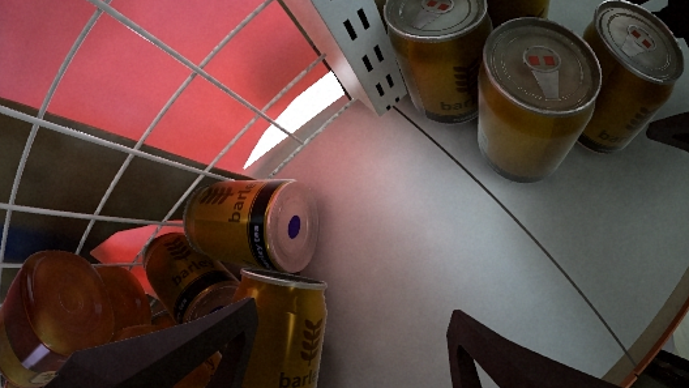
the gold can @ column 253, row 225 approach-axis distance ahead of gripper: 7 cm
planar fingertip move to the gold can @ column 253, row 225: left 6 cm / up 1 cm
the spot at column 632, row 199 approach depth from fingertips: 6 cm
